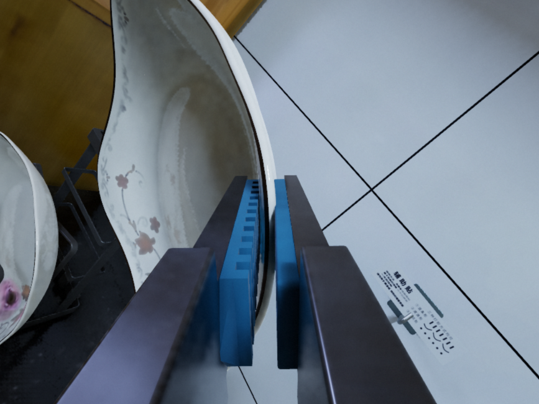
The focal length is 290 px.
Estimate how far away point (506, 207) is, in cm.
29.1
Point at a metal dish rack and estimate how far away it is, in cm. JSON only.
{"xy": [71, 178], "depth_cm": 36.6}
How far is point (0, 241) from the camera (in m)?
0.330
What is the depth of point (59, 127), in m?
0.442
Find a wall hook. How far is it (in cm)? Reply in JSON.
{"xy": [412, 307], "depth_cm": 31.9}
